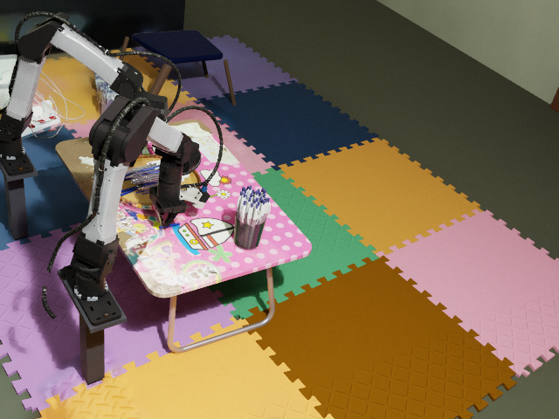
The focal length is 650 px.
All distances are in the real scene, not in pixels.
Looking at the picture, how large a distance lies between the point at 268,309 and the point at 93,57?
2.858 feet

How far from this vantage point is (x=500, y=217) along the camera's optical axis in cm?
258.5

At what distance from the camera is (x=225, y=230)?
177.1 centimetres

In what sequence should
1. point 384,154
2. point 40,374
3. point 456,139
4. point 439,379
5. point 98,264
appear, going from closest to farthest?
point 98,264, point 40,374, point 439,379, point 384,154, point 456,139

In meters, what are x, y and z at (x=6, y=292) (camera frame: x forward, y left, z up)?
(1.850, 0.775, -0.237)

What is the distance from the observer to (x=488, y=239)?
243.4cm

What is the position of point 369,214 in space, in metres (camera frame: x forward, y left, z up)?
(2.445, -0.336, -0.018)

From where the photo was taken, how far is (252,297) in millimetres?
1991

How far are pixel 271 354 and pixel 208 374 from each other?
19.0cm

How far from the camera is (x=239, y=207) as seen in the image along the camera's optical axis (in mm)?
1670

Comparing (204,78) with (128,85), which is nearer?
(128,85)

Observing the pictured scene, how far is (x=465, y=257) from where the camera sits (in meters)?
2.32

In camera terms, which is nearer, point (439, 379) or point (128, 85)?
point (128, 85)

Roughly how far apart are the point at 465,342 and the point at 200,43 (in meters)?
1.70

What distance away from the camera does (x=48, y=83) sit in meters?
2.87

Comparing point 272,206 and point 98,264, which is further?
point 272,206

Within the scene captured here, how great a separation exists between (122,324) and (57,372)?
0.23m

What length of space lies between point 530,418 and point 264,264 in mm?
857

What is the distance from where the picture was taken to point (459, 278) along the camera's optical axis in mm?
2219

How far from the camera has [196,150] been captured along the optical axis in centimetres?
167.7

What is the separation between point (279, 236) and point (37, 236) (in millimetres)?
813

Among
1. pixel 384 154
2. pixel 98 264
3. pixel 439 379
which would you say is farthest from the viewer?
pixel 384 154

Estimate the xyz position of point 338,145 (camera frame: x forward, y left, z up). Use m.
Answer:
(2.830, -0.256, 0.279)
